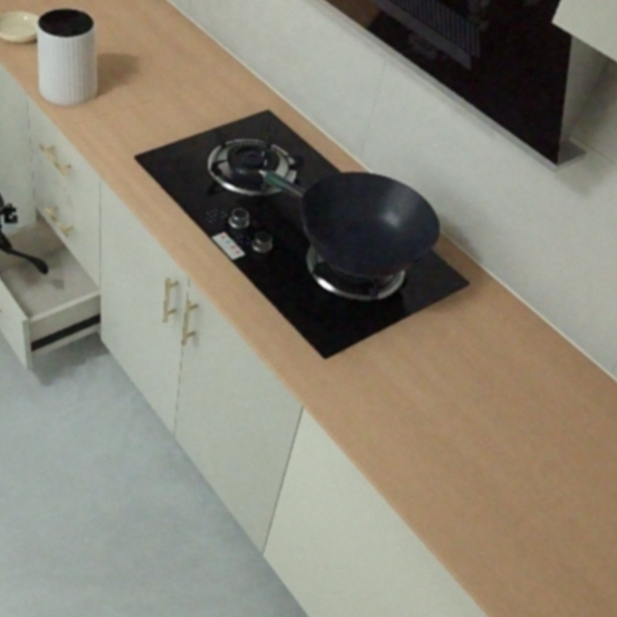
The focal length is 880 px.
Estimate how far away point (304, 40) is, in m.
2.236
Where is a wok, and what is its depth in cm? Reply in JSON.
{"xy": [391, 222], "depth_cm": 196.0}
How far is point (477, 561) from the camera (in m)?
1.489
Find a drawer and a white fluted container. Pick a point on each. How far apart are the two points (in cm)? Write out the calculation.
Drawer: pixel (86, 242), depth ≈ 244.4 cm
White fluted container: pixel (61, 73), depth ≈ 223.0 cm
Difference across the image ≈ 41.9 cm
Depth difference = 244.4 - 223.0 = 21.4 cm
Total distance = √(difference across the image² + depth difference²) = √(41.9² + 21.4²) = 47.0 cm
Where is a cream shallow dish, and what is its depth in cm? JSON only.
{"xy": [12, 22], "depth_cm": 254.3}
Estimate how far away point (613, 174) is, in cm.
162.5
